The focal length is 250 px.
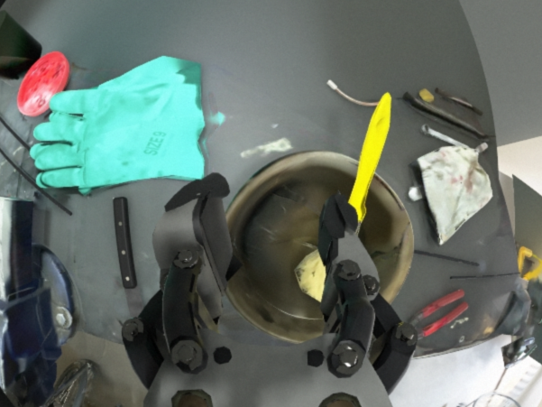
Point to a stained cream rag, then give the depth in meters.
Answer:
(453, 180), 0.270 meters

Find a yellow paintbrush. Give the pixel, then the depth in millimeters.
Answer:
(369, 157), 201 millimeters

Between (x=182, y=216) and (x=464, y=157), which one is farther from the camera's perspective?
(x=464, y=157)

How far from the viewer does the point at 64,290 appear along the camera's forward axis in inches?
8.59

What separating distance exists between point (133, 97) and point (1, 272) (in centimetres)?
25.3

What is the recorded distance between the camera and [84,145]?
23.1cm

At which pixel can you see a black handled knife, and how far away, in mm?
[125,249], 238 mm

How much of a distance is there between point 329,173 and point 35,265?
1.233ft

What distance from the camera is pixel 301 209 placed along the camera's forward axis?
272mm

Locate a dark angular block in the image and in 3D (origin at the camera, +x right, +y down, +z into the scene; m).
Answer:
(513, 318), at (0.499, 0.232, 0.294)

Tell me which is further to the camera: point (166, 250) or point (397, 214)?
point (397, 214)

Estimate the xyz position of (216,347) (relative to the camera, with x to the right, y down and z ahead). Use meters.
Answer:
(-0.015, 0.041, 0.062)

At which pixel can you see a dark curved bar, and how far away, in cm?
(479, 136), 31.0 cm

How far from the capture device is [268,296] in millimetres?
255

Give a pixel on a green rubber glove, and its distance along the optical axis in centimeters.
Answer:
[149,139], 25.0 centimeters

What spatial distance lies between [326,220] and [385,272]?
17.2 centimetres

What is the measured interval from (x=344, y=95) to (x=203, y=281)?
0.28 meters

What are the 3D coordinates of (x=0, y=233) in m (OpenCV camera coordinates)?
(-0.281, 0.030, 0.145)

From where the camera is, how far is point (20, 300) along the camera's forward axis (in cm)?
16.0

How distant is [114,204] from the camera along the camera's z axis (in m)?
0.24

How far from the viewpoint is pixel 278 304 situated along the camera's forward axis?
0.820 ft

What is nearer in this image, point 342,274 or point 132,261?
point 342,274

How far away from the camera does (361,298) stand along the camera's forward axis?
6.9 centimetres
